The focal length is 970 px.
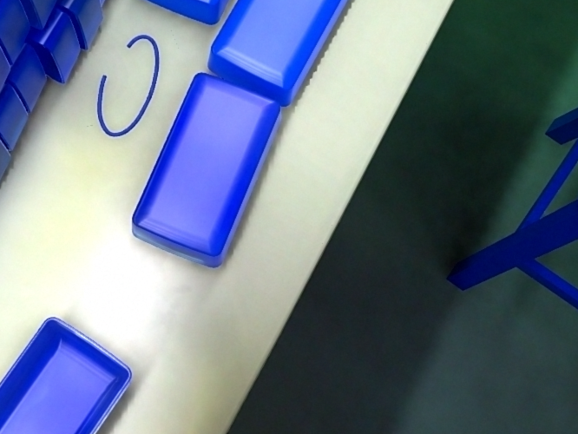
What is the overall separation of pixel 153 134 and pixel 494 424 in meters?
0.93

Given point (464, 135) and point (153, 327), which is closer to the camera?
point (153, 327)

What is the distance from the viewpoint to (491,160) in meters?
1.61

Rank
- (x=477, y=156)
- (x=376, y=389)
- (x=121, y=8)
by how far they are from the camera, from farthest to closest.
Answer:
(x=477, y=156) > (x=376, y=389) > (x=121, y=8)

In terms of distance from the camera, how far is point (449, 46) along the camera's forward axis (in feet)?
5.41

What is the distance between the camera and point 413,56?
2.676ft

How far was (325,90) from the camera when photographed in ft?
2.63

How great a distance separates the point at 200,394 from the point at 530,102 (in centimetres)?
106.3

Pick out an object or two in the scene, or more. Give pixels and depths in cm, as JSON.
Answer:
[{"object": "blue case", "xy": [73, 397], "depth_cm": 72.8}]

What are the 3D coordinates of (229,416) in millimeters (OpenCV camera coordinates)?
(-45, 151, 737)

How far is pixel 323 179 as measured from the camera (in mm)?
785

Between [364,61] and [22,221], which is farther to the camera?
[364,61]

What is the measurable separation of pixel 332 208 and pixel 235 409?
0.576ft

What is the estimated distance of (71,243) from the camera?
75.7cm

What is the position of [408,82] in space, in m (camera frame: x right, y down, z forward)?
(0.099, -0.112, 0.811)

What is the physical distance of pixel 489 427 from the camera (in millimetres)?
1508

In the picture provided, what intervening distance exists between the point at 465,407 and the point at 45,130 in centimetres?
94.4

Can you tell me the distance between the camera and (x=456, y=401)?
1.51m
